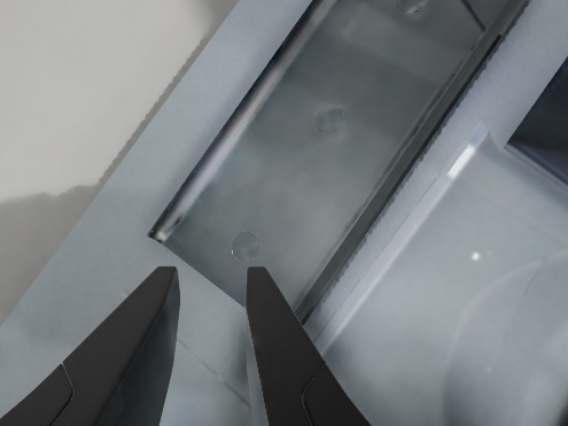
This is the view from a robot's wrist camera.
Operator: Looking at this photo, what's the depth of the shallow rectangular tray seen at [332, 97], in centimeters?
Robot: That's 19.7 cm.
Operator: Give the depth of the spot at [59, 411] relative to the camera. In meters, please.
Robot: I'd estimate 0.070 m.
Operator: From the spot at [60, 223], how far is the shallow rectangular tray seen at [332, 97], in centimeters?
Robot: That's roughly 12.4 cm.
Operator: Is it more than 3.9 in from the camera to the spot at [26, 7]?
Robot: Yes.
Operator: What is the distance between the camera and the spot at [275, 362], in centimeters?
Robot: I'd say 8.1 cm.
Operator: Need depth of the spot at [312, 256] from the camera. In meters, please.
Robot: Estimated at 0.186 m.
